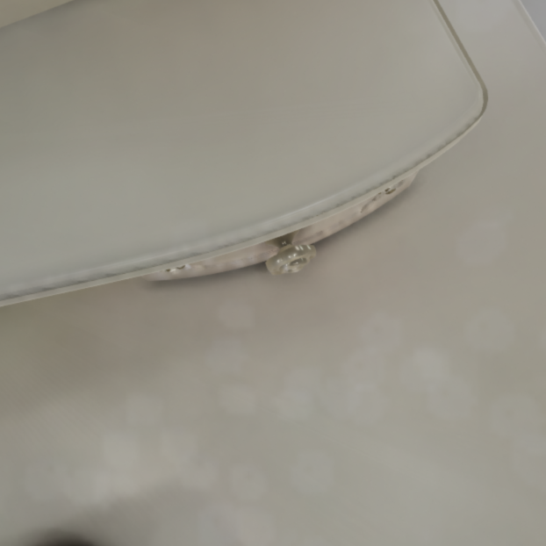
The depth of the spot at pixel (453, 422) is 21.9 centimeters.
From where the picture was taken, the spot at pixel (313, 46) is about 17.9 centimeters away.
The scene depth at the spot at pixel (532, 325) is 23.0 centimeters.
